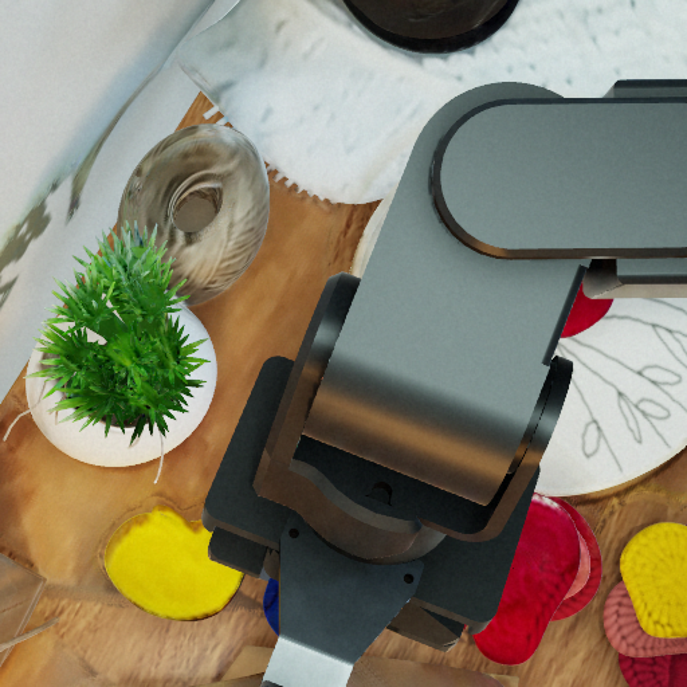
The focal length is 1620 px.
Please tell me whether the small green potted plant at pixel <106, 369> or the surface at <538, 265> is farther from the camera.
The small green potted plant at pixel <106, 369>

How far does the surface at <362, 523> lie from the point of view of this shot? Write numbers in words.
Four hundred eighty-seven millimetres

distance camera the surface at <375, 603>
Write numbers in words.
Five hundred twenty-one millimetres

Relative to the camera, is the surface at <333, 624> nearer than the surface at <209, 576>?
Yes

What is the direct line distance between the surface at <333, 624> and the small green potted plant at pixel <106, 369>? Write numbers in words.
One hundred eighteen millimetres

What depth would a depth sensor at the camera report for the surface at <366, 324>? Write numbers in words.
Four hundred forty-six millimetres

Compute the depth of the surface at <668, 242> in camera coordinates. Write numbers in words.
Four hundred thirty-five millimetres

